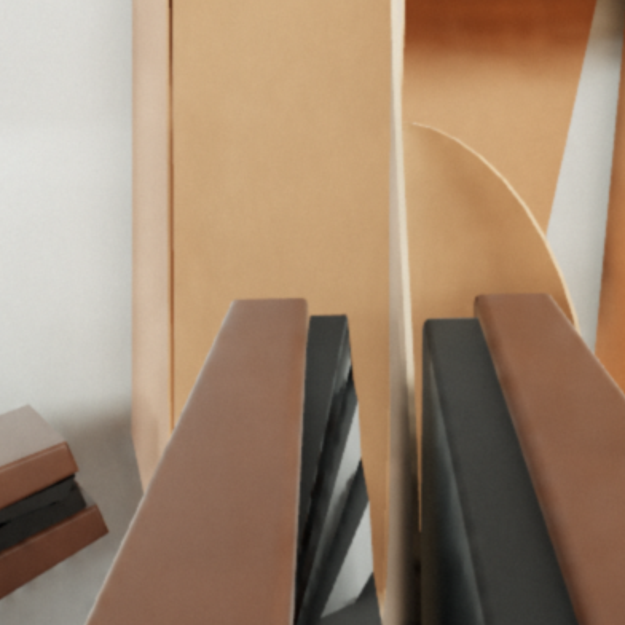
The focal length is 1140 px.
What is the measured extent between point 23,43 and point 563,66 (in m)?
0.10

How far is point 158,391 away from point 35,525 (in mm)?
25

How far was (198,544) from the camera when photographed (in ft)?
0.13

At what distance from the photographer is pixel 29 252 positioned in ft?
0.69

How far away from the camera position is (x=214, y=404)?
5.1 centimetres

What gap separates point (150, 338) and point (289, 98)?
75 millimetres

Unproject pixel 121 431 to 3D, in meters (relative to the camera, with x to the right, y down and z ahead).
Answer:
(-0.037, 0.023, 0.221)

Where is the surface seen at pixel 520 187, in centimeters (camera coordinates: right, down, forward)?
(4.1, -2.5, 22.5)

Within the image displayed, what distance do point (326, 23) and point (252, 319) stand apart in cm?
4.5

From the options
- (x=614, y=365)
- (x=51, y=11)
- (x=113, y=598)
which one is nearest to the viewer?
(x=113, y=598)

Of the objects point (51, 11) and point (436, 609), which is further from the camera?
point (51, 11)

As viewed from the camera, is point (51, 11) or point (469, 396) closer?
point (469, 396)

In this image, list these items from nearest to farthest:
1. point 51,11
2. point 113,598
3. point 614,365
1. point 113,598
2. point 51,11
3. point 614,365

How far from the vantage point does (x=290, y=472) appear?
0.148 feet

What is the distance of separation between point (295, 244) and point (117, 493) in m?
0.13

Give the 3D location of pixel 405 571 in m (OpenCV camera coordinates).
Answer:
(0.005, 0.014, 0.063)

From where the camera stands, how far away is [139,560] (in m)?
0.04

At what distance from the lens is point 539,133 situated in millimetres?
224

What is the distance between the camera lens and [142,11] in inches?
6.94

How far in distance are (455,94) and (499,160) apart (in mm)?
16

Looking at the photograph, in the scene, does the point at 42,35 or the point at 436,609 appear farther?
the point at 42,35

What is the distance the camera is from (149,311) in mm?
175

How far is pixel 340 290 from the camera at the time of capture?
0.10 m
